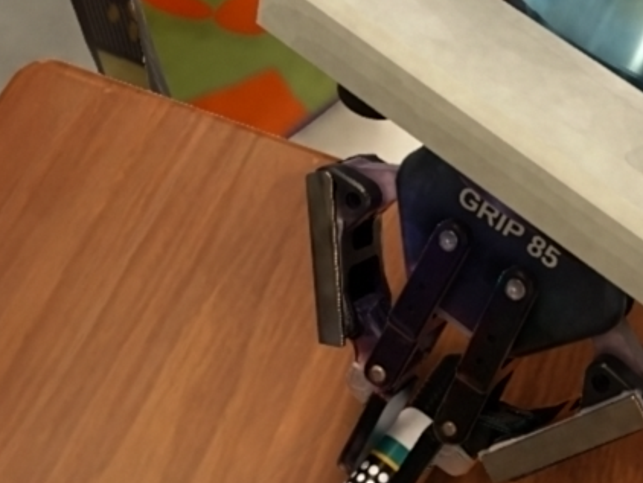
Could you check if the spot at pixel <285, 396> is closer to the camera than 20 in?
Yes.
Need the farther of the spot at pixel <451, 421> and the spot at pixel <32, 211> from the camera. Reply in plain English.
the spot at pixel <32, 211>
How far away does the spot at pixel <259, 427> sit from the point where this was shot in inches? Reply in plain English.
Maybe 16.4 in.
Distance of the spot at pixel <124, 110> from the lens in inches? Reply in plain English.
Looks like 18.9 in.
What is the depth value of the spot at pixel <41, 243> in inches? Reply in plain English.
17.9 in, roughly.
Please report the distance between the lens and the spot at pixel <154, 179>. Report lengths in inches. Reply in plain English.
About 18.3 in.
